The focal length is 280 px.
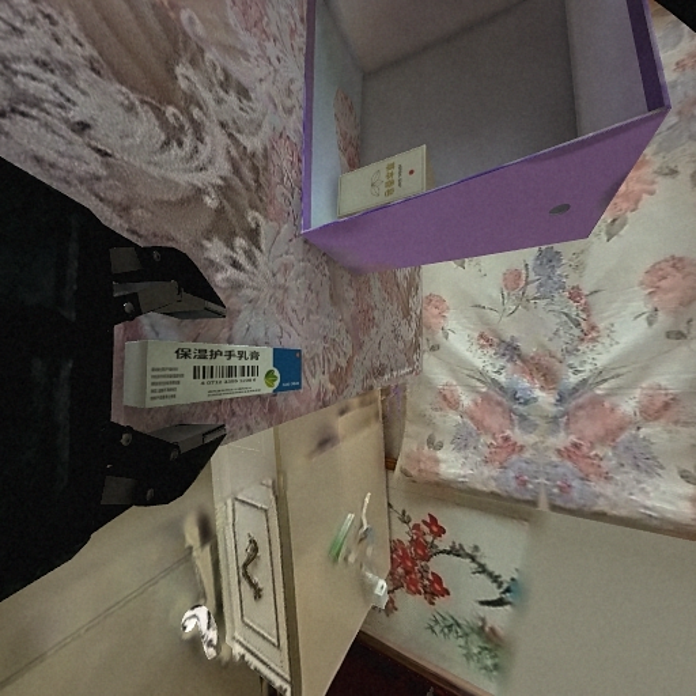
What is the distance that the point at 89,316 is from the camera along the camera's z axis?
6.7 cm

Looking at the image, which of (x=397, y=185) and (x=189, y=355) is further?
(x=397, y=185)

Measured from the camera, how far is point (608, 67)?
0.207 m

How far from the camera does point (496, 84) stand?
314 mm

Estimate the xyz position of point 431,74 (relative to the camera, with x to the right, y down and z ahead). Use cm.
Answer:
(10.6, -34.6, 35.2)

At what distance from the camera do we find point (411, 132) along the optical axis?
1.156 feet

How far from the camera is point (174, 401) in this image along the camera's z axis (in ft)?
0.455

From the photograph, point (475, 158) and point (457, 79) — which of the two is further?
point (457, 79)

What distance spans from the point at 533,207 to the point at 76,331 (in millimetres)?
286

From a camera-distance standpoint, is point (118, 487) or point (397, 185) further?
point (397, 185)

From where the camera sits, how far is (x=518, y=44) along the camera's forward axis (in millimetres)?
311

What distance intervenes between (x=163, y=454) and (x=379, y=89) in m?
0.497

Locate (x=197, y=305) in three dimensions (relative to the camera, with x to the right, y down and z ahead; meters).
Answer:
(-0.070, -0.020, 0.130)

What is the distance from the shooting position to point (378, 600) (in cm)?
80.1

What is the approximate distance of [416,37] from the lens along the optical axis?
13.80 inches

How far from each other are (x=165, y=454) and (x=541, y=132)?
1.372 ft

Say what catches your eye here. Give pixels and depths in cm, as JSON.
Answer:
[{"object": "green packet", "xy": [345, 537], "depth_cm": 72.0}]

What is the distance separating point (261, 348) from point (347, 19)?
0.425m
